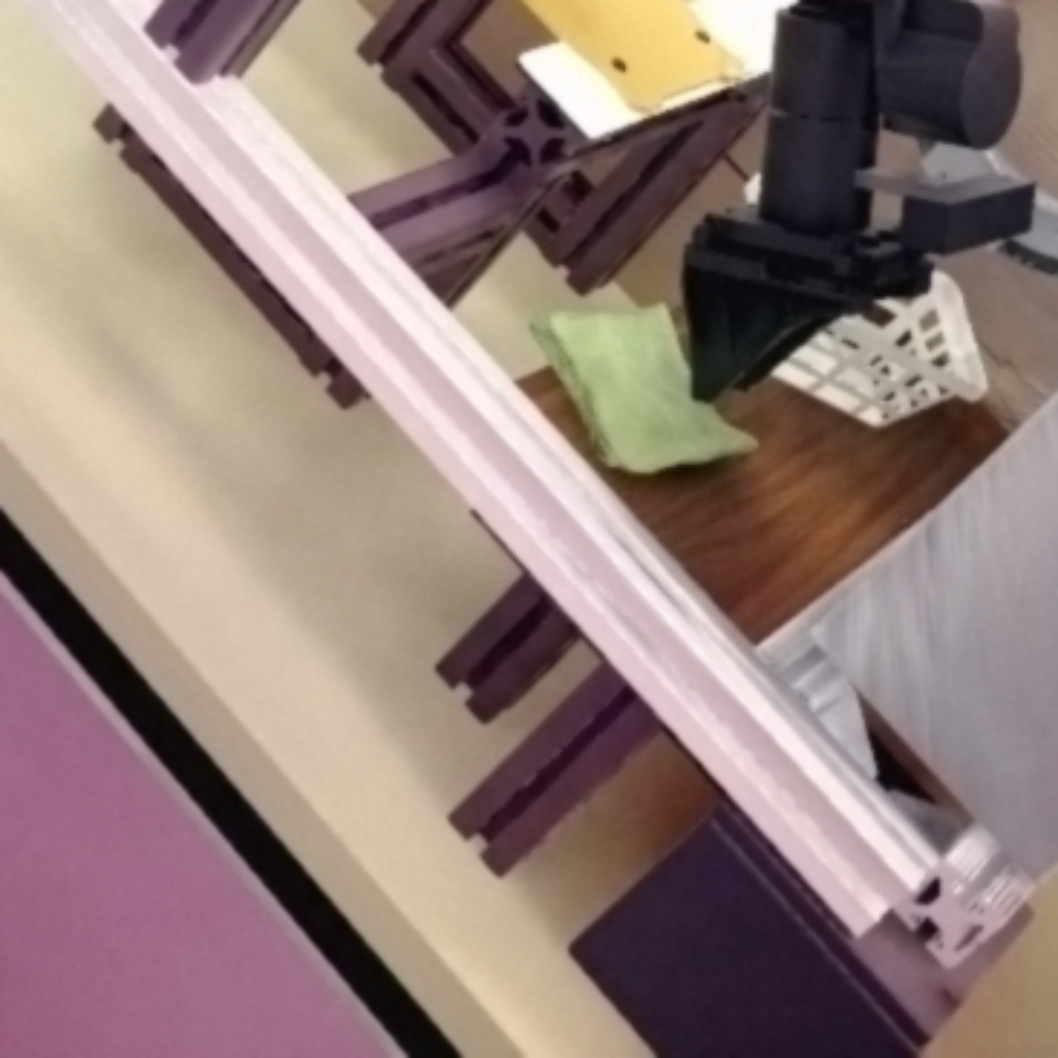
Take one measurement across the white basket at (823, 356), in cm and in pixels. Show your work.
Physical size ≈ 9.5 cm
Edge pixels: (825, 400), (971, 327)
Size in the image = sqrt((971 - 825)^2 + (400 - 327)^2) = 163 px
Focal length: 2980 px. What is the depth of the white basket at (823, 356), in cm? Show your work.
Distance = focal length * physical size / size in the image = 2980 * 9.5 / 163 = 173.7 cm
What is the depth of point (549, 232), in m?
1.828
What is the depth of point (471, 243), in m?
1.504
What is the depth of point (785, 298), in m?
1.479
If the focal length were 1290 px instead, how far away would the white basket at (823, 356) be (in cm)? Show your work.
Distance = focal length * physical size / size in the image = 1290 * 9.5 / 163 = 75.2 cm
